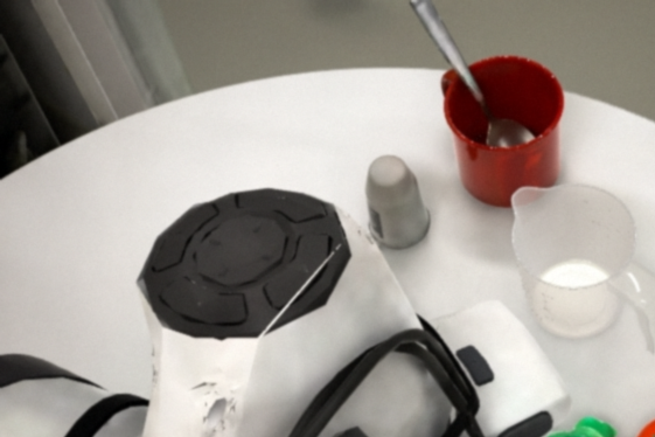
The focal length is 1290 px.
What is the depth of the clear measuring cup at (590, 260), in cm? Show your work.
True size ≈ 10.5 cm
Edge pixels: (585, 184), (596, 334)
Size in the image = sqrt((596 - 585)^2 + (334 - 184)^2) = 150 px
Distance = focal length * true size / size in the image = 1290 * 10.5 / 150 = 90.3 cm
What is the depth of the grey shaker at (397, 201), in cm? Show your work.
True size ≈ 4.1 cm
Edge pixels: (366, 205), (422, 199)
Size in the image = sqrt((422 - 366)^2 + (205 - 199)^2) = 56 px
Distance = focal length * true size / size in the image = 1290 * 4.1 / 56 = 94.4 cm
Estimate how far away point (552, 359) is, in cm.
90.0
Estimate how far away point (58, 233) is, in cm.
99.6
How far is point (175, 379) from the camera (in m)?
0.413
